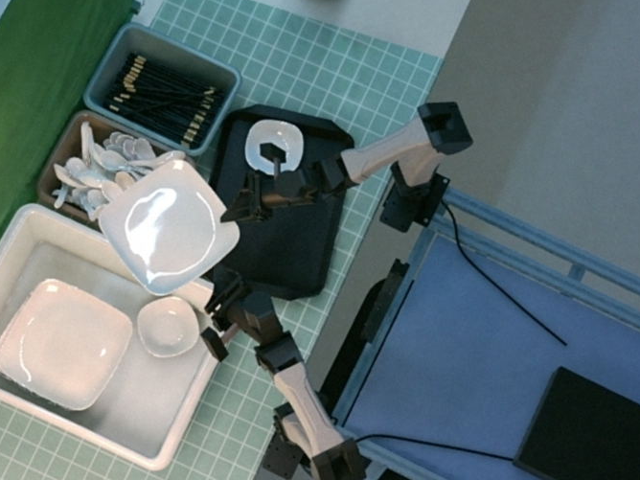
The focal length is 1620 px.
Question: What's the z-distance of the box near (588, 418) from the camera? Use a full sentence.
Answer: The camera's distance to the box near (588, 418) comes out to 3.51 m.

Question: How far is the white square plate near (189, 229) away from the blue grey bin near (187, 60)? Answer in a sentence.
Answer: The estimated distance from the blue grey bin near (187, 60) to the white square plate near (189, 229) is 0.47 m.

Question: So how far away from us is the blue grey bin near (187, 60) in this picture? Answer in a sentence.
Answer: The estimated depth of the blue grey bin near (187, 60) from the camera is 3.64 m.

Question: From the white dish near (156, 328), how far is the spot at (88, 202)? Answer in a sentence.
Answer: The distance of the white dish near (156, 328) from the spot at (88, 202) is about 0.31 m.

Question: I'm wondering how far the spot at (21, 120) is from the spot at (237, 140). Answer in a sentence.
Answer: The distance separating the spot at (237, 140) and the spot at (21, 120) is roughly 0.60 m.

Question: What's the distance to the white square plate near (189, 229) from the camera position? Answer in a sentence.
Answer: The camera is separated from the white square plate near (189, 229) by 3.36 m.

